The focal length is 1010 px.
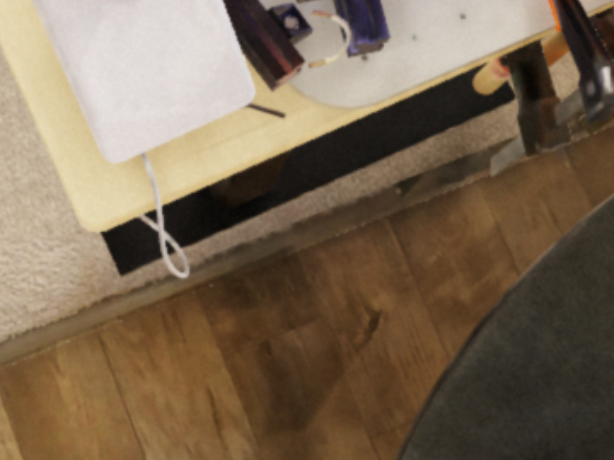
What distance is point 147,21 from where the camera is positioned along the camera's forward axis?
1.899ft

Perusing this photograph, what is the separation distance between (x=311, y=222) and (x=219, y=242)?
0.454 ft

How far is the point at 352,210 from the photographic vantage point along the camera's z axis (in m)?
1.501

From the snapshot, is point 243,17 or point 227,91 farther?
point 243,17

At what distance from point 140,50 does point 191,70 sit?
32 mm

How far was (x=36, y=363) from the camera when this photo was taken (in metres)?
1.401

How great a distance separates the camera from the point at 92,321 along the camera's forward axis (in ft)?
4.651

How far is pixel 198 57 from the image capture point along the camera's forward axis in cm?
58.9

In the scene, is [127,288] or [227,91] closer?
[227,91]

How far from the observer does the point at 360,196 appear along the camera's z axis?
59.40 inches

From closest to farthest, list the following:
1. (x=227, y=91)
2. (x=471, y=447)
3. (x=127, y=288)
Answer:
(x=227, y=91) → (x=471, y=447) → (x=127, y=288)

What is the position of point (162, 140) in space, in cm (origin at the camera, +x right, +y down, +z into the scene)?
(-8.8, -5.4, 61.2)

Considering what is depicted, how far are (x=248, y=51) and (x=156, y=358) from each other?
0.820 m

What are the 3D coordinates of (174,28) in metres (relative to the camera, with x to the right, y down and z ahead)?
(-0.077, -0.118, 0.583)

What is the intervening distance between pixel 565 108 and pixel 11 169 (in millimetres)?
921

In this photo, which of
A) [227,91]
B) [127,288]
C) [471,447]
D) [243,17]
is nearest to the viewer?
[227,91]

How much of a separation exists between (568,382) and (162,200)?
31.4 cm

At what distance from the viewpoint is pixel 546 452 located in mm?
722

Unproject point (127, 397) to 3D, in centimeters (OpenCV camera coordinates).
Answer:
(-25.0, 23.3, 141.2)

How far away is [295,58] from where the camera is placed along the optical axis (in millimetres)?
672

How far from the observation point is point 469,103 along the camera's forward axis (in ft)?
4.852

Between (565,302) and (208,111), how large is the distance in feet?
1.008

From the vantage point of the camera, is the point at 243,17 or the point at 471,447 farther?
the point at 471,447
